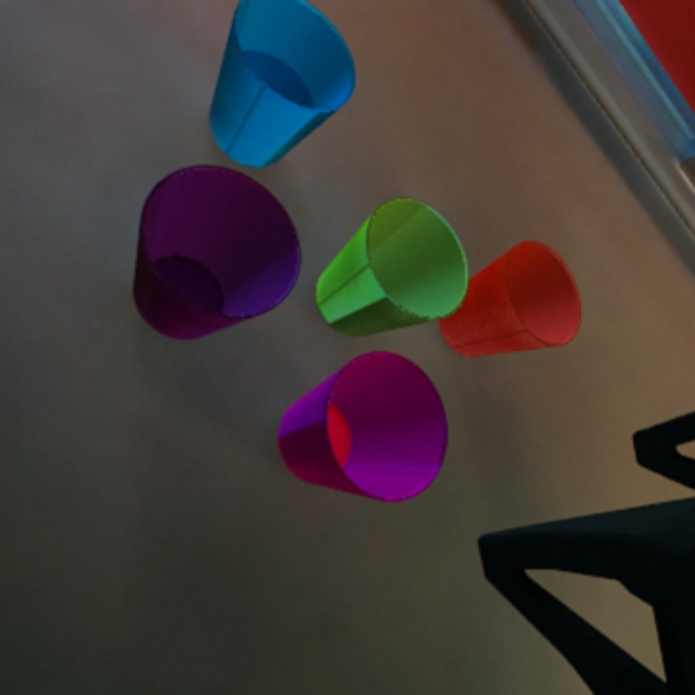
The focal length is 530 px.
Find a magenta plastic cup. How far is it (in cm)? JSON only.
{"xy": [390, 435], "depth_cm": 31.5}
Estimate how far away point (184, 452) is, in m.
0.290
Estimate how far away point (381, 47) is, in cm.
46.0
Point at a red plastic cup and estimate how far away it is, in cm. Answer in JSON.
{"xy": [533, 278], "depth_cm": 39.6}
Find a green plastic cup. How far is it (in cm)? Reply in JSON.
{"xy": [417, 286], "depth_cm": 35.4}
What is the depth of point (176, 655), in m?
0.264
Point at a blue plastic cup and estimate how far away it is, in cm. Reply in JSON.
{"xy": [250, 118], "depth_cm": 30.3}
